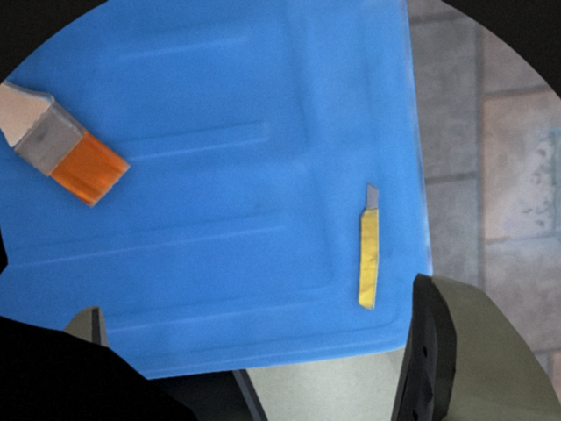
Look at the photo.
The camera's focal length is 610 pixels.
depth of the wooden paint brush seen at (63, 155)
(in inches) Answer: approx. 11.7 inches
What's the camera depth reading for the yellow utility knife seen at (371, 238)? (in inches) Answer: approx. 12.6 inches
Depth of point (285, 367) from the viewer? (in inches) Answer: approx. 22.4 inches
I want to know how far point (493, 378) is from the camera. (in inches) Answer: approx. 3.5 inches
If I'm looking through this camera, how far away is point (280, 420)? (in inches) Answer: approx. 22.9 inches
